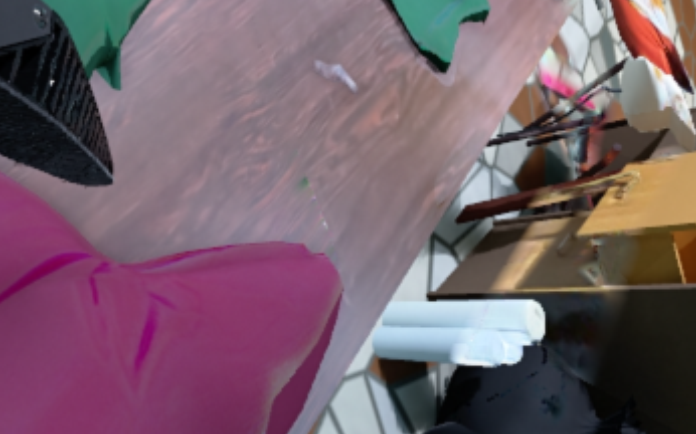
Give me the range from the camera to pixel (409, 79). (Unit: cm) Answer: 68
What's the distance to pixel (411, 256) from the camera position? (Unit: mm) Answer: 649
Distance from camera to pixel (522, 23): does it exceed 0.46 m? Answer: yes
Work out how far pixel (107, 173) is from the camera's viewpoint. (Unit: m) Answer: 0.17
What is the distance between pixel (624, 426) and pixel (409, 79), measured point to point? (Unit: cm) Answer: 125
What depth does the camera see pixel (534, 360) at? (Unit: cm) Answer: 154
